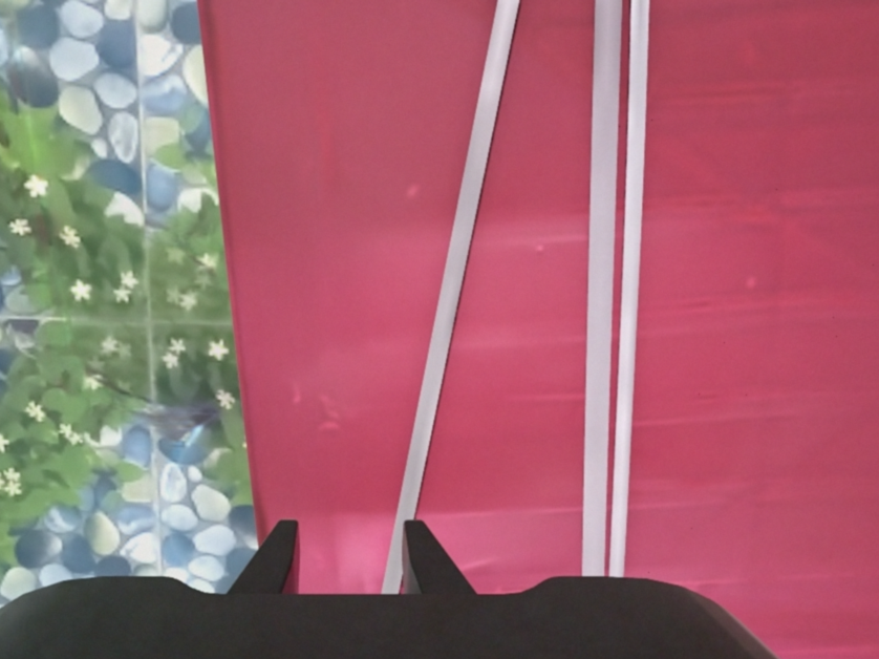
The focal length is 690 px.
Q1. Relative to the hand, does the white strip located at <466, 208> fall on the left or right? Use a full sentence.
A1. The lateral correction needed for the white strip located at <466, 208> is to the right.

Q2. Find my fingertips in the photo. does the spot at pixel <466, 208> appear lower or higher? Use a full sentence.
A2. The spot at pixel <466, 208> is higher in the photo.

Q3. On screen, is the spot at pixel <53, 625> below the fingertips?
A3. Yes.

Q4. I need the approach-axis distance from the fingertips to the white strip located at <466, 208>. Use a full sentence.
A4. Along the gripper's pointing direction, the white strip located at <466, 208> lies ahead of the fingertips by 0.167 metres.

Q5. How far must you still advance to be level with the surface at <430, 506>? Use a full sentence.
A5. The forward distance from the fingertips along the gripper's pointing direction to the surface at <430, 506> is 0.129 metres.

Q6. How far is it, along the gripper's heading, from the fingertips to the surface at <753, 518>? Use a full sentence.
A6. The gripper's remaining advance to be level with the surface at <753, 518> is 0.128 metres.

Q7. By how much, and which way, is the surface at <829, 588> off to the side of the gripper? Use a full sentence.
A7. The TCP must translate sideways to align with the surface at <829, 588>, by 0.224 metres right.

